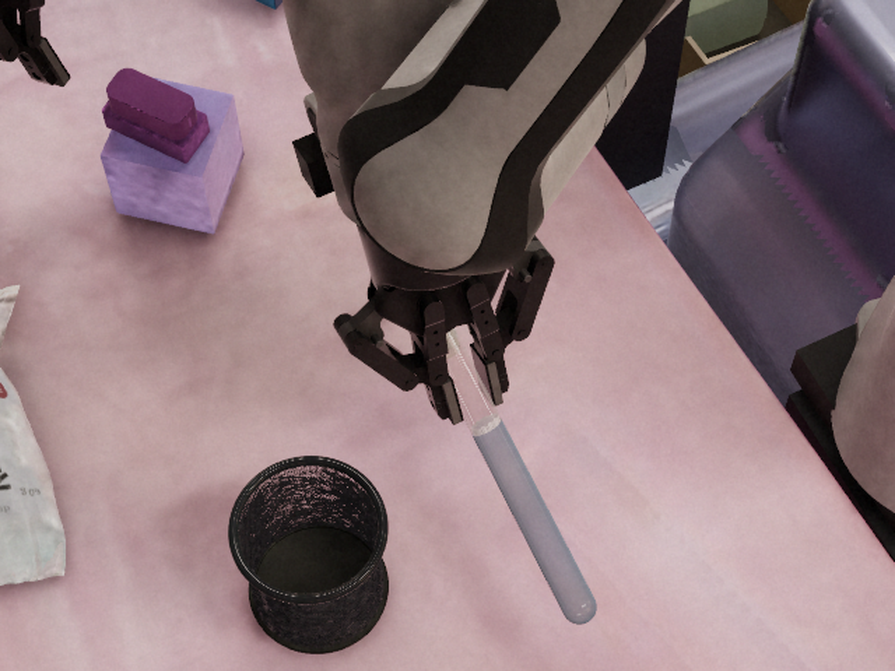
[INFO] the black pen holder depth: 1.2 m
